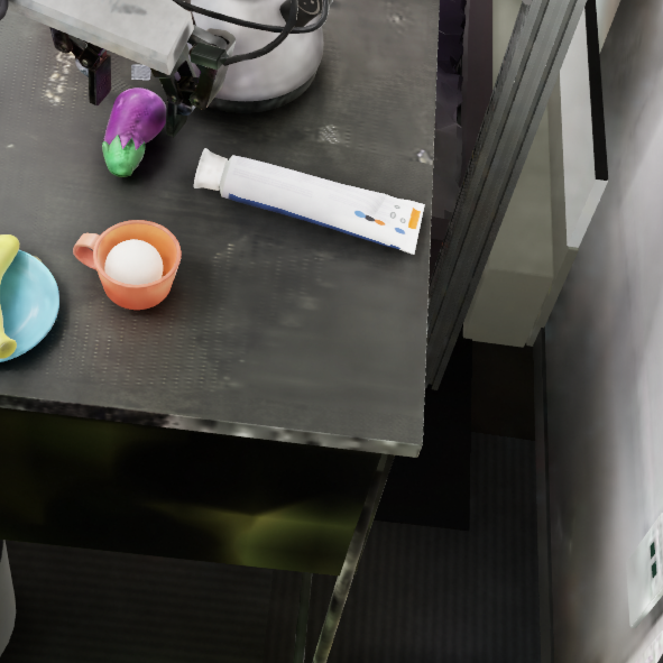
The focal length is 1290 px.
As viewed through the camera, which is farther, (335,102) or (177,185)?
(335,102)

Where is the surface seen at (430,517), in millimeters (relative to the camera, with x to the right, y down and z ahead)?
(129, 242, 1693)

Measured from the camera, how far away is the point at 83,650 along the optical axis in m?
1.552

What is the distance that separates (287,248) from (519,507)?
33.71 inches

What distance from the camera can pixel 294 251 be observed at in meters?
0.970

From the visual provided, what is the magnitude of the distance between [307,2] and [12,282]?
0.302 meters

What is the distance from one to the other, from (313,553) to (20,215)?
1.154 ft

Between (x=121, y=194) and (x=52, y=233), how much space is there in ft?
0.203

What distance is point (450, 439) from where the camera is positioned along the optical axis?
1762 millimetres

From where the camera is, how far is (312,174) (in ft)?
3.330

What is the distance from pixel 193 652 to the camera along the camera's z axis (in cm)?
156.5

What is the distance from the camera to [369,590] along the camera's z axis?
1633 mm

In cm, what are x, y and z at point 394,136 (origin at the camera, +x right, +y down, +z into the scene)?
(5.1, -16.0, 104.9)

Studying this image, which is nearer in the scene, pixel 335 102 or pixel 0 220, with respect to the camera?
pixel 0 220

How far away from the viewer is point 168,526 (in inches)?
40.58

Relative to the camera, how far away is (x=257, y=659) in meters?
1.569
